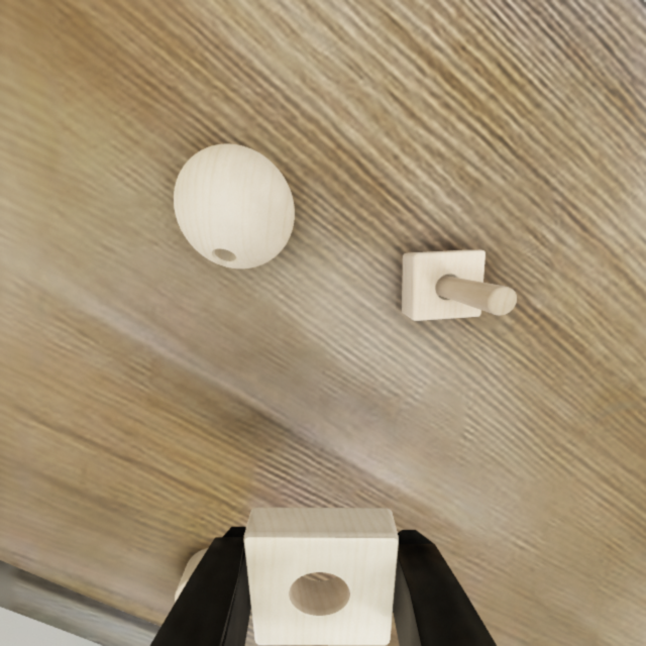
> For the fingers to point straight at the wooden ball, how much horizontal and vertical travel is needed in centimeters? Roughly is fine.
left 3; up 11
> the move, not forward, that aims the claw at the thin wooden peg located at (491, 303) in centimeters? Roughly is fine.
right 5; up 8
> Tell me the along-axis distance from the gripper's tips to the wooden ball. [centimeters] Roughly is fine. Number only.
2
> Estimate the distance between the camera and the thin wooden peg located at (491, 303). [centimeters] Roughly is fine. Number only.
8
